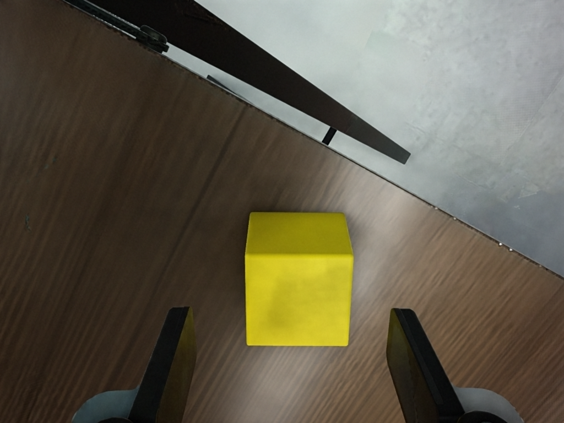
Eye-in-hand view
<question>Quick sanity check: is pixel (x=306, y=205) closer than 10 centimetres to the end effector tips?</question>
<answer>Yes</answer>
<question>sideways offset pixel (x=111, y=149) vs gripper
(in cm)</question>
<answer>Left: 7.3 centimetres</answer>
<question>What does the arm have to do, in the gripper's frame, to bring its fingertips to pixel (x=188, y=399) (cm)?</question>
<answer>Left: 5.0 centimetres / down: 8.4 centimetres / forward: 3.8 centimetres</answer>
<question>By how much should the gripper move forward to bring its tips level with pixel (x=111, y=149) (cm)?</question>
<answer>5.9 centimetres</answer>
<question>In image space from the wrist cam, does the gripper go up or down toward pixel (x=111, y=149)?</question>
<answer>Up</answer>
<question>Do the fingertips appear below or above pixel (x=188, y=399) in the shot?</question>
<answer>Above</answer>
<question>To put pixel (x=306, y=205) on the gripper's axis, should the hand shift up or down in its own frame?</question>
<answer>Up</answer>
